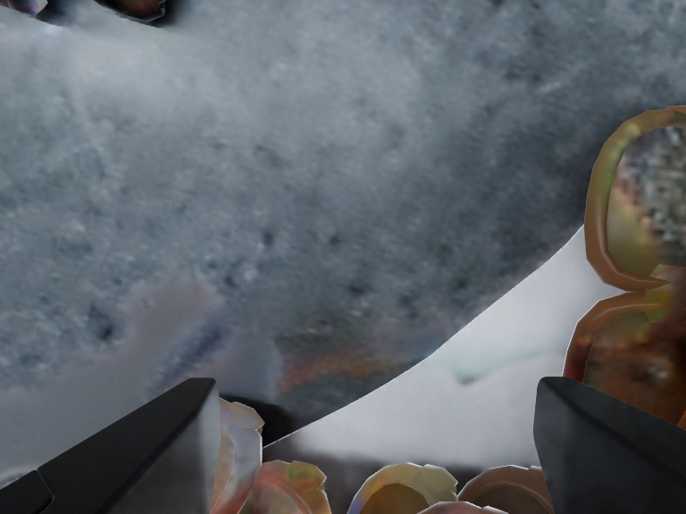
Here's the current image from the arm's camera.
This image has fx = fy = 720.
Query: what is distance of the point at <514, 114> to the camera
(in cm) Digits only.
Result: 21.1
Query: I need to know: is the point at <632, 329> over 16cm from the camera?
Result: yes
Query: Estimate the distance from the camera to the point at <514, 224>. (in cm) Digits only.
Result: 21.7
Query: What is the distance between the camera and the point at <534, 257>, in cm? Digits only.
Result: 21.9
